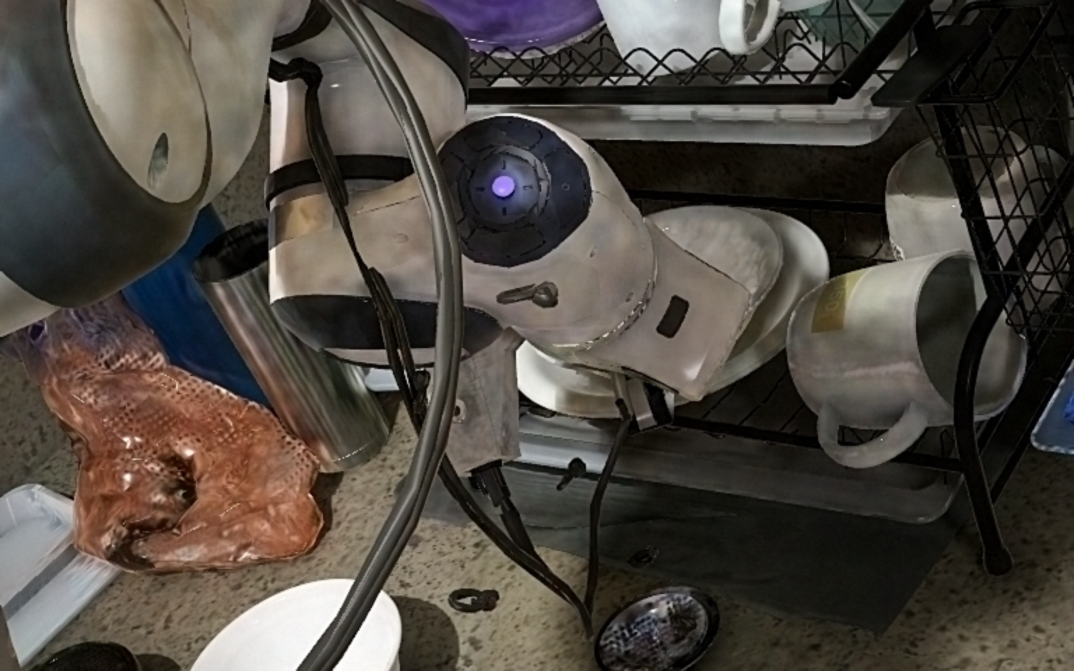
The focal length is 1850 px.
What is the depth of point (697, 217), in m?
1.287
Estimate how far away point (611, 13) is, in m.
1.050
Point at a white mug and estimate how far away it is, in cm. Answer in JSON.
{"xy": [876, 319], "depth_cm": 102.3}
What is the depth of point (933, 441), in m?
1.124
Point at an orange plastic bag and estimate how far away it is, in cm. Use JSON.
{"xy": [224, 485], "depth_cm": 134.8}
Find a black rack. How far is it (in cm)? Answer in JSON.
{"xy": [751, 421], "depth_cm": 119.9}
